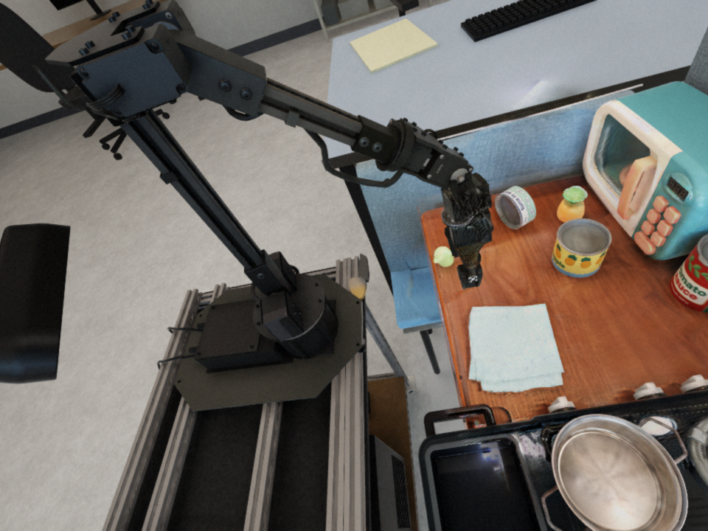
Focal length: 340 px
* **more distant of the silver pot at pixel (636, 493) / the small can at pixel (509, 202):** small can
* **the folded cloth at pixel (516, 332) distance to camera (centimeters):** 45.6
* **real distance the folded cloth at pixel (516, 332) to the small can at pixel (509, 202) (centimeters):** 21.3
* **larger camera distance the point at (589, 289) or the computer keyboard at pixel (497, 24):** computer keyboard at pixel (497, 24)
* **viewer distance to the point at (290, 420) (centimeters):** 50.0
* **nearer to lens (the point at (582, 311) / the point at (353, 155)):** point at (582, 311)
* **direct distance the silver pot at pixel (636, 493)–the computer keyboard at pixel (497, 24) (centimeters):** 107.7
